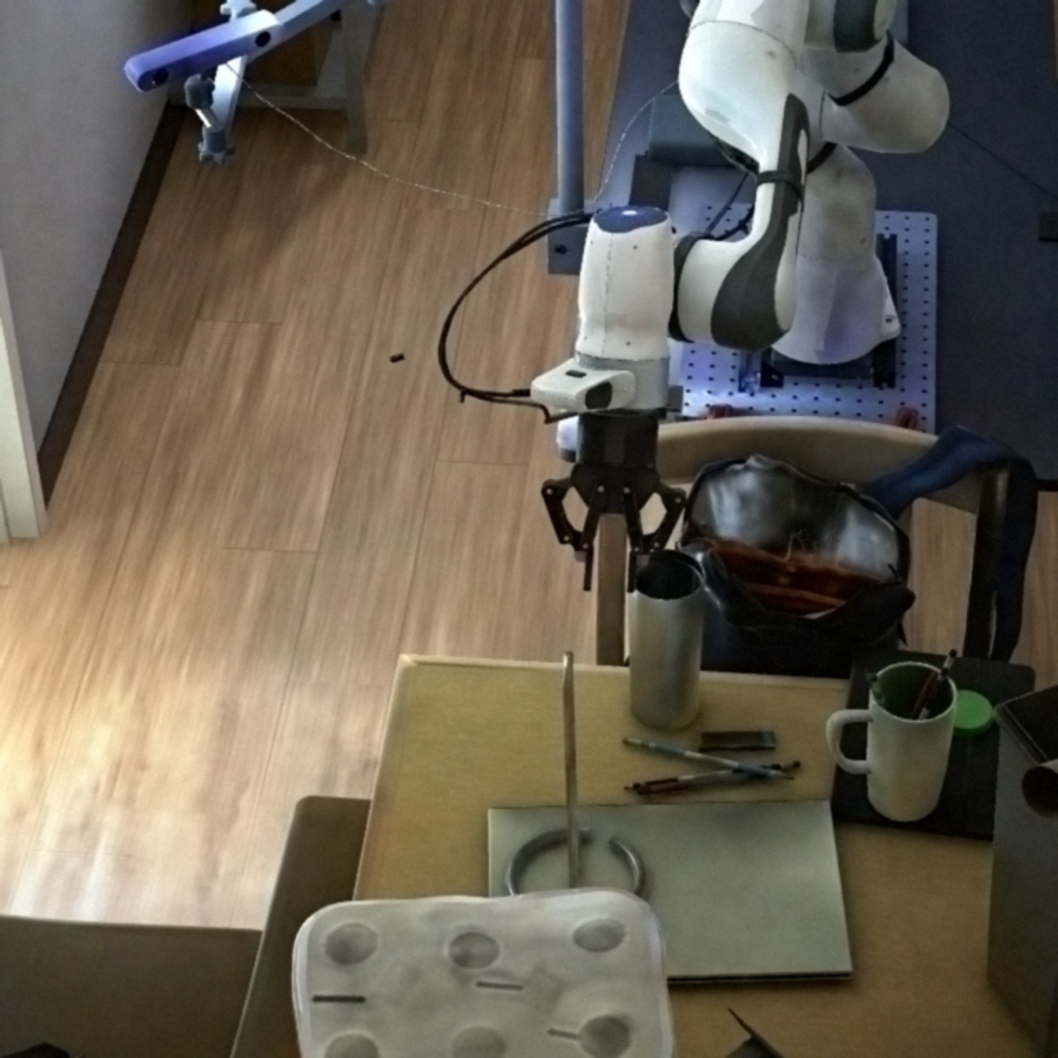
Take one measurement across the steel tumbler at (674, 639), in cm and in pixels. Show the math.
Real size ~ 7.6 cm
Edges: (628, 639), (702, 639)
Size in the image = 702 - 628 = 74 px
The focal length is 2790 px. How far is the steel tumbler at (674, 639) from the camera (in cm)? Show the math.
Distance from the camera = focal length * real size / size in the image = 2790 * 7.6 / 74 = 286.5 cm
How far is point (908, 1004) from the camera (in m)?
2.660
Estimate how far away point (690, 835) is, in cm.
280.1
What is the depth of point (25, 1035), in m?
3.012
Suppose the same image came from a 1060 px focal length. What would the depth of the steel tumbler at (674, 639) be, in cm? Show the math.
Distance from the camera = focal length * real size / size in the image = 1060 * 7.6 / 74 = 108.9 cm
